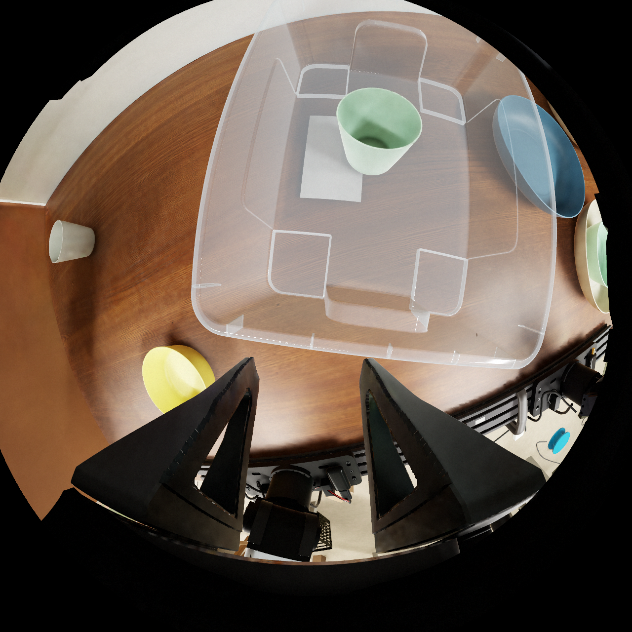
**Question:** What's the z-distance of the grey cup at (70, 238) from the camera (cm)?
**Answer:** 22.8 centimetres

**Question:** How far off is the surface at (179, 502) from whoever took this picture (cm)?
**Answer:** 3.1 centimetres

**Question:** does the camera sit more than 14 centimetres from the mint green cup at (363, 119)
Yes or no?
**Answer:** Yes

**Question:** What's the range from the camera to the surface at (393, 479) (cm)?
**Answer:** 6.8 centimetres

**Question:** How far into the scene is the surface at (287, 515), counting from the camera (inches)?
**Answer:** 7.6 inches

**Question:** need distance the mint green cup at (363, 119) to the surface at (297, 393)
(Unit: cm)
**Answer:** 34.2 centimetres

